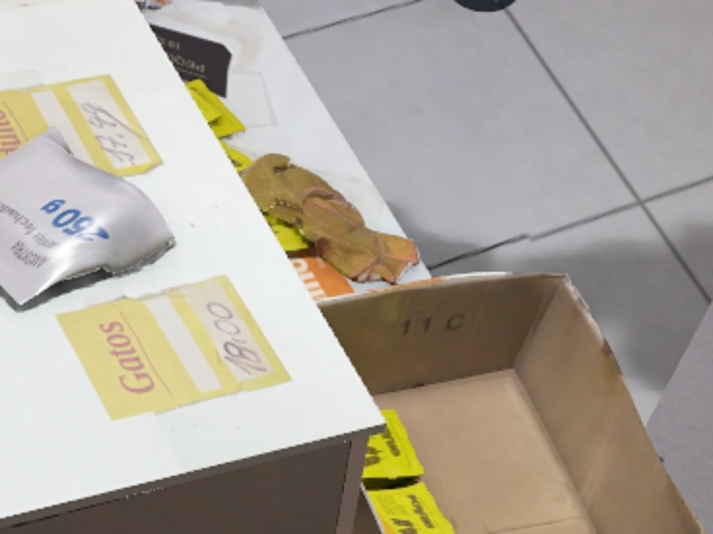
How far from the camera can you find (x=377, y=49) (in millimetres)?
3458

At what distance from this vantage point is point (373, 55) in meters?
3.45

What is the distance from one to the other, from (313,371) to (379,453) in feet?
1.33

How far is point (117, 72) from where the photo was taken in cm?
190.0

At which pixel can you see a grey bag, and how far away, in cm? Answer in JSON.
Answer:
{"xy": [65, 230], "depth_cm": 172.8}

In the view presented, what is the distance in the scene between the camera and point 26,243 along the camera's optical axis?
172.1cm

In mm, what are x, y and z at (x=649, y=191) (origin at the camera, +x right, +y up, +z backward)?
(420, 109, -3340)

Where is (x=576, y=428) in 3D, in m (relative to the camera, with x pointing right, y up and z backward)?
(0.207, -0.152, -2.200)

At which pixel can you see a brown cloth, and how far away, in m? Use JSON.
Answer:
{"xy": [377, 251], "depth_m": 2.334}

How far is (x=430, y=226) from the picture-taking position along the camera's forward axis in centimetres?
326.2

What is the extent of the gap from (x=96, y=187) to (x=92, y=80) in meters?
0.16

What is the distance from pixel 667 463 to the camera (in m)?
2.56

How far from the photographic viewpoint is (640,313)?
3.20 m

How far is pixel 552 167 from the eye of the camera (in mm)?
3350

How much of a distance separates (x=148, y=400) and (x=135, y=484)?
7.6 cm
